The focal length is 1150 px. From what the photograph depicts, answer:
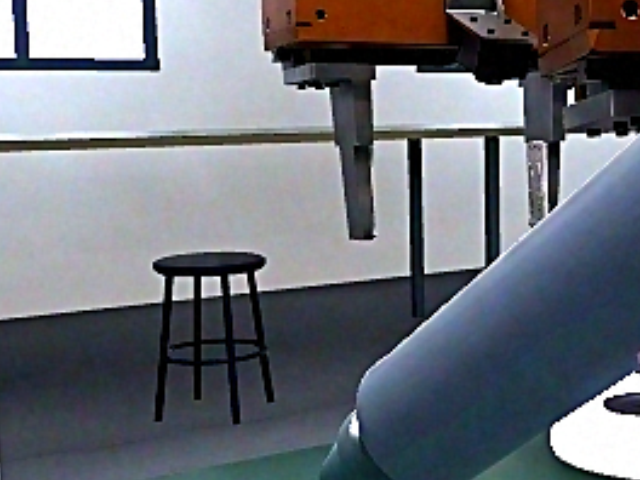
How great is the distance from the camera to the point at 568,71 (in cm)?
28.8

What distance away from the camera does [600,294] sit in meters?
0.192

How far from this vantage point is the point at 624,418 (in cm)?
31.5

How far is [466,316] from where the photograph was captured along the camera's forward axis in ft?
0.717

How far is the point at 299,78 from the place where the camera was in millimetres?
476

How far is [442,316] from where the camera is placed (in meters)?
0.228

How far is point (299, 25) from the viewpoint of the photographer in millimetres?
456

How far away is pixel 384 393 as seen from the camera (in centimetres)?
23.7
